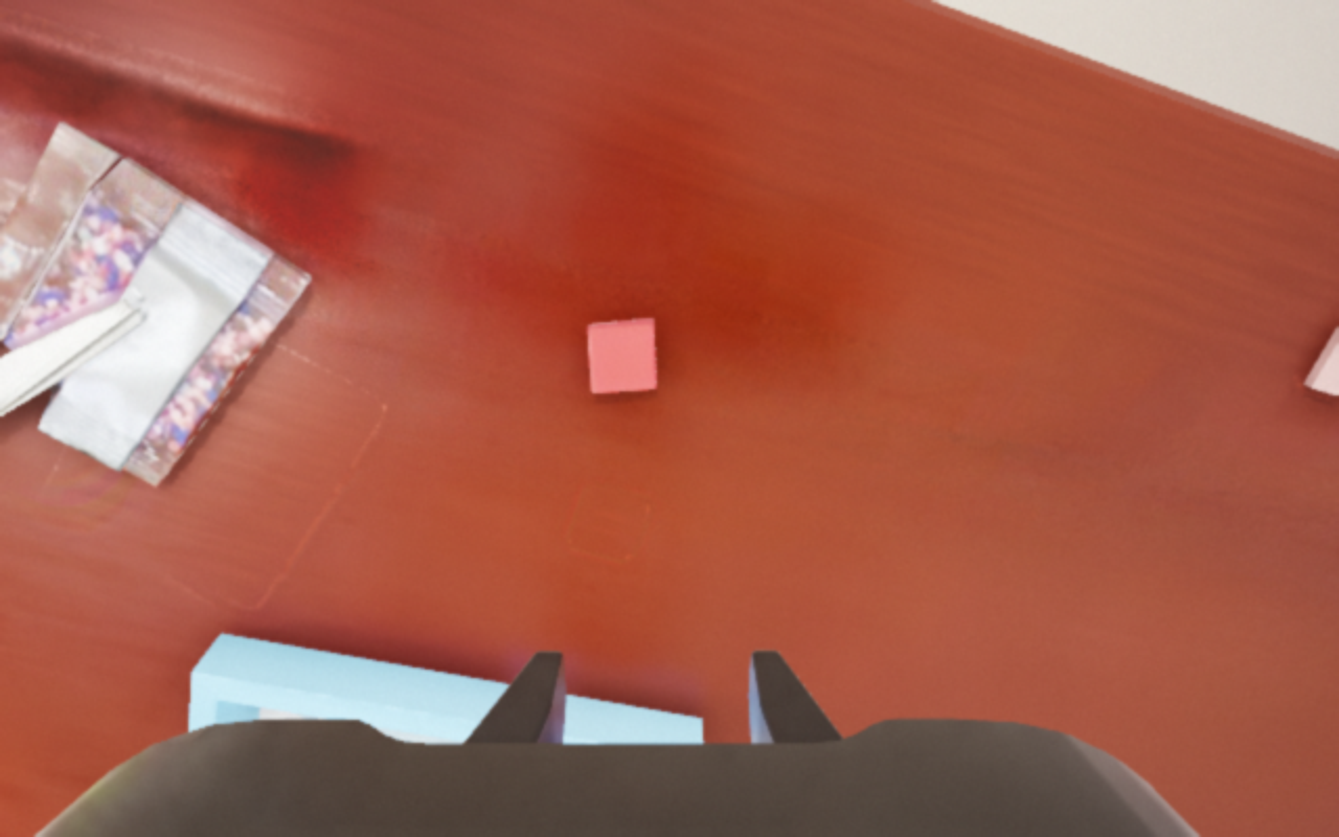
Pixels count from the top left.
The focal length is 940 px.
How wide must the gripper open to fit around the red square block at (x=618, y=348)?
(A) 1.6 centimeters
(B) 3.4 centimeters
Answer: (A)
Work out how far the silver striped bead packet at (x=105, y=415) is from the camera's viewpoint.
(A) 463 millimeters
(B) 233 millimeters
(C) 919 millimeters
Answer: (B)
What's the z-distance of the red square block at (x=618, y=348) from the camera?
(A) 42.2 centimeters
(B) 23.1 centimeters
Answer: (B)
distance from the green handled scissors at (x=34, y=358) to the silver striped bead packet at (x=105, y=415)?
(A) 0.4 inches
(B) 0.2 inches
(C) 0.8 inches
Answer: (C)
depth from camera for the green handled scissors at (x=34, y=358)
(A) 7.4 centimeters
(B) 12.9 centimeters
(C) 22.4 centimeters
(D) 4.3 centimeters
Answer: (C)
